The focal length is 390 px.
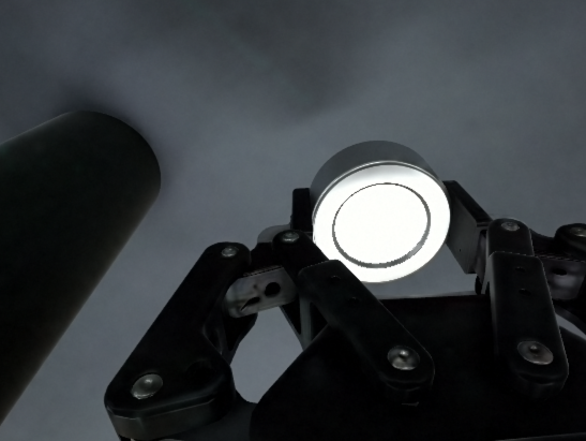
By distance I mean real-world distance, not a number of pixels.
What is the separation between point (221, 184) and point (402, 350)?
195mm

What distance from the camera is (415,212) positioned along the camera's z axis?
0.150m

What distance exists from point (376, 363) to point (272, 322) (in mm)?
242

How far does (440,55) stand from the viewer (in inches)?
8.47

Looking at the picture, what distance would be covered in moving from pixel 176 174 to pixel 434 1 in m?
0.176

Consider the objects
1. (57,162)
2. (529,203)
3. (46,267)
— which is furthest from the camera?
(529,203)

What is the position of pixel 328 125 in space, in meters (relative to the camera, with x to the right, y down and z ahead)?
(0.021, -0.057, 0.234)

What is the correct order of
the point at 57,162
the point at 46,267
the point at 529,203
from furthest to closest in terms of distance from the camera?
the point at 529,203 → the point at 57,162 → the point at 46,267

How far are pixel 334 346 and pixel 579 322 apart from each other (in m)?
0.083

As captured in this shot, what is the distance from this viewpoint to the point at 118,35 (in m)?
0.211

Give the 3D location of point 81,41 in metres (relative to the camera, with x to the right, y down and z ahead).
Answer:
(-0.111, -0.094, 0.212)

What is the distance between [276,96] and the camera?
0.226 m

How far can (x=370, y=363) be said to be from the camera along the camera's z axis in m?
0.074

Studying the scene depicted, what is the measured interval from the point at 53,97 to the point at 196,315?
0.195 meters

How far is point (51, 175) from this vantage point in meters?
0.159

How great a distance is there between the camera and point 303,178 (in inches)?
9.85

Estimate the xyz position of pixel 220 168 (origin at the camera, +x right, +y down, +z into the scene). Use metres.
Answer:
(-0.045, -0.032, 0.247)

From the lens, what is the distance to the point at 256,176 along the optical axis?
0.818 ft

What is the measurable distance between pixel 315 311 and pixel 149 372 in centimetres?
4.2

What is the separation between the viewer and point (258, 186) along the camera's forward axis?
25.3 centimetres

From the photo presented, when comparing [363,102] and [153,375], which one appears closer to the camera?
[153,375]

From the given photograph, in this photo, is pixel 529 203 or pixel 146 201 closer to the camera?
pixel 146 201
